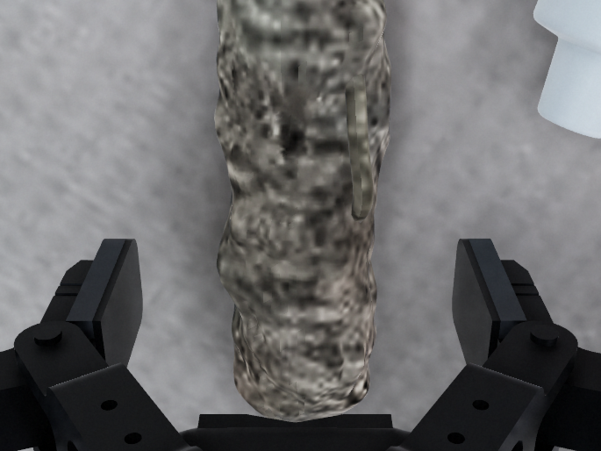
> From where this photo was taken, how far away is the mottled brown cylinder near (333,18), in inches? No need to be exact. Say it as you would aloud.
seven inches
> What is the distance between pixel (111,16) and pixel (369,182), measured point to point, in inches? No need to be exact. Say it as you would aloud.
three inches
> Guess how far pixel (122,146) is from the lens. (in inches) No need to be exact. Say it as you would aloud.
nine inches
> Check: pixel (338,244) nearer than 20 inches to camera? Return a boolean.
true
> Would you say pixel (111,16) sits under 4 inches away from the camera? Return a boolean.
false
